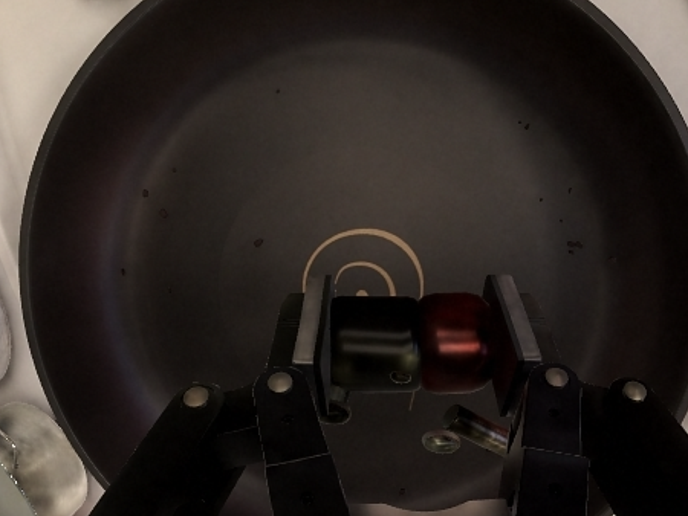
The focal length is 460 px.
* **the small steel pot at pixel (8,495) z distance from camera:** 25 cm.
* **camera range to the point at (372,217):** 21 cm.
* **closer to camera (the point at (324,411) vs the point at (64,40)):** The point at (324,411).
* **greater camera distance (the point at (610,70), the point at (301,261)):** The point at (301,261).
